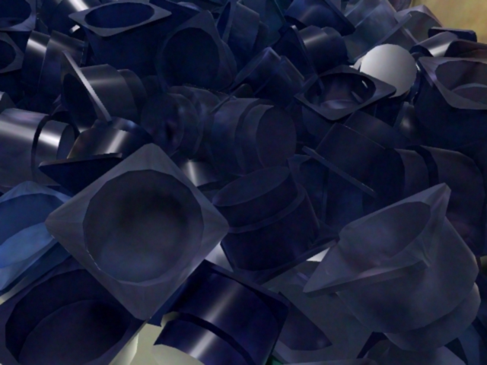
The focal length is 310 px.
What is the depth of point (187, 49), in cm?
19.1
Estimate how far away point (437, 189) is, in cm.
9.9
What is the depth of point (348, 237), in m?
0.118
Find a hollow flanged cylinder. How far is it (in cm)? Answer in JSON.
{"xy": [144, 201], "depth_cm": 11.9}
